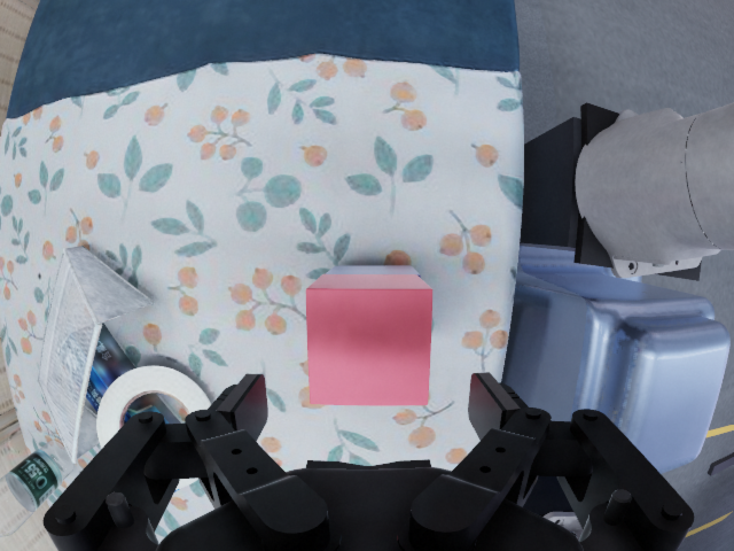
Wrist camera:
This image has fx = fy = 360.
Which of these two is further from the camera: the pinkish-red cube seen at (x=375, y=352), point (x=196, y=153)? Answer: Point (x=196, y=153)
Find the depth of the white mesh rack seen at (x=78, y=327). Answer: 27.1 centimetres
If I drew a straight line from point (x=507, y=23) to the white mesh rack seen at (x=78, y=327), how long would it be? Answer: 53.6 centimetres
Is distance camera to point (x=279, y=82) smaller than 67 centimetres? (Y/N) Answer: Y
Distance of point (x=507, y=23) from the lens? Answer: 30.5 centimetres
Verify: point (x=360, y=451) has smaller depth from the camera than point (x=638, y=157). (Y/N) Answer: N
